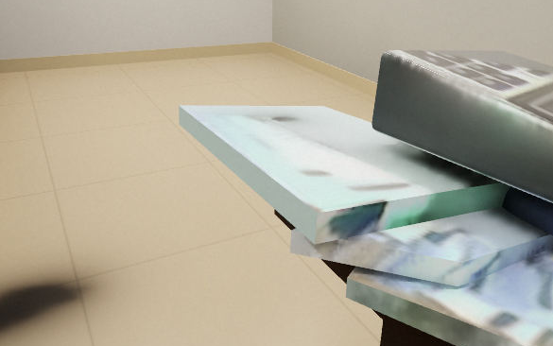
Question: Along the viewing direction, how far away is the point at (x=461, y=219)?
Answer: 0.203 m

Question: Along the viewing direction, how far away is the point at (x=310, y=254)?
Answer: 0.190 m

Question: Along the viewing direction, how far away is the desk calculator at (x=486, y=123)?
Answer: 0.182 m

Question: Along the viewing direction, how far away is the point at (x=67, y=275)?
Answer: 1.436 m

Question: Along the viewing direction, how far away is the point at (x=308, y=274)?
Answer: 1.436 m

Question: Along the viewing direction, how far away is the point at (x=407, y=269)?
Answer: 0.180 m

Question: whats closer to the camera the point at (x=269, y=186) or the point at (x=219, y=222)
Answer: the point at (x=269, y=186)

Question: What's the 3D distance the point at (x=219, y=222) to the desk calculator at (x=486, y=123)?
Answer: 1.548 m

